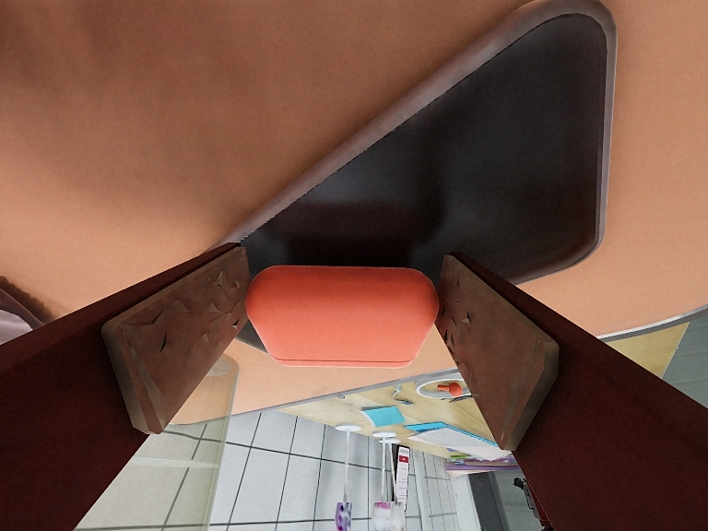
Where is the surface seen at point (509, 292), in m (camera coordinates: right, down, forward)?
(0.029, 0.005, 0.043)

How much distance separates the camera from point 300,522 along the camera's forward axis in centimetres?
46.4

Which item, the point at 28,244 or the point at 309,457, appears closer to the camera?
the point at 28,244

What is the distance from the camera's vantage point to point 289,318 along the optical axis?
6.0cm

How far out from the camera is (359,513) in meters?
0.58

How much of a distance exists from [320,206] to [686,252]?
140 millimetres

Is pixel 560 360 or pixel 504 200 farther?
pixel 504 200

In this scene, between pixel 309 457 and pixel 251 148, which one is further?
pixel 309 457

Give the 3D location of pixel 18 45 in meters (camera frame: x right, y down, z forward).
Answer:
(-0.075, -0.049, 0.051)

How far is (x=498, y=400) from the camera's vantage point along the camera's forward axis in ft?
0.13

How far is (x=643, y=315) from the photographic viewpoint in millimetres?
120

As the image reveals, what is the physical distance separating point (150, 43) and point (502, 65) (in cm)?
7.5

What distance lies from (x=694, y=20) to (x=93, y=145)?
0.476 ft

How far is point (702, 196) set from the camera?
0.238 ft

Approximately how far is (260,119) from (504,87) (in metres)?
0.06

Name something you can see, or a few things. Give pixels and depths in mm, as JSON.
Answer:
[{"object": "white dress form", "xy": [398, 512], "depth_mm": 570}, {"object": "coral earbud case", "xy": [293, 334], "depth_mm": 64}]

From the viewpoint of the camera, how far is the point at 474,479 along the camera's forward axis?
1009mm

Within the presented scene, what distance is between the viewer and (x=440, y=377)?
30.6 centimetres
